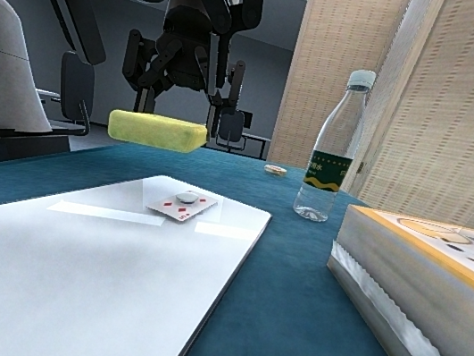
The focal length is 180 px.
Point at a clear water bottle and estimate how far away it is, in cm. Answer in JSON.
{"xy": [327, 175], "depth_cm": 26.8}
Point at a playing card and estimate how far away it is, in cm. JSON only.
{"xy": [187, 212], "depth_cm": 21.3}
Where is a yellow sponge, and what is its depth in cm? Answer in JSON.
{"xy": [140, 132], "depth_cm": 15.0}
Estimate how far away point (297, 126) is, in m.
1.208
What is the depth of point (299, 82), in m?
1.127
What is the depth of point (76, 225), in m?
0.158
